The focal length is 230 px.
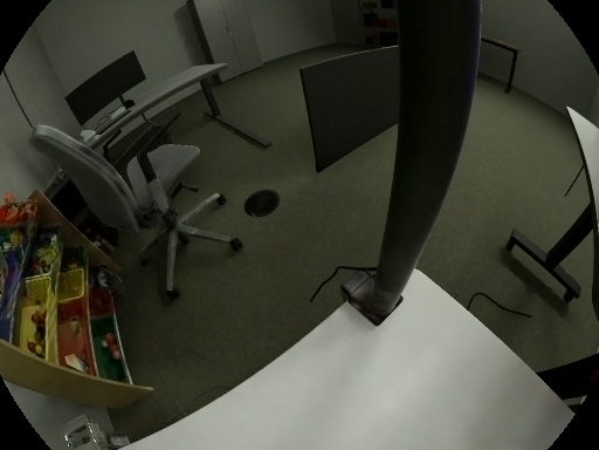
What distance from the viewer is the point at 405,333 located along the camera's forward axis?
0.710 ft

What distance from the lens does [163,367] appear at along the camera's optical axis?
0.784 metres

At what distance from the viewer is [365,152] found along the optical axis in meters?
1.428

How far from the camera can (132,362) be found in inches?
31.49

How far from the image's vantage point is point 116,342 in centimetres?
76.0

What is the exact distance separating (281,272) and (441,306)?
0.829m

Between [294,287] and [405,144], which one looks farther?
[294,287]

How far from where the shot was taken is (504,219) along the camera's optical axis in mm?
920

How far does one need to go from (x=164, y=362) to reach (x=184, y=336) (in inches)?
6.79

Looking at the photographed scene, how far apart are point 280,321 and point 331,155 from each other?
98.4cm

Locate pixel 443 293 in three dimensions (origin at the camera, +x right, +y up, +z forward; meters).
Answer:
(0.174, -0.083, 0.232)

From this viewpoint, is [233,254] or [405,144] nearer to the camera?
[405,144]

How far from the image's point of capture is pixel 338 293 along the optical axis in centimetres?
90.0

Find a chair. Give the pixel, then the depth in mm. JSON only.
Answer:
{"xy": [97, 195], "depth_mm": 688}

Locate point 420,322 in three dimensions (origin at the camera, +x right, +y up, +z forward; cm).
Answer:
(13.7, -11.0, 21.9)

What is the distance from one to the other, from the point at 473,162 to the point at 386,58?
900 millimetres

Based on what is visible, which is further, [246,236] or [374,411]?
[246,236]

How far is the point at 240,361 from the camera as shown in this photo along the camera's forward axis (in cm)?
78.3
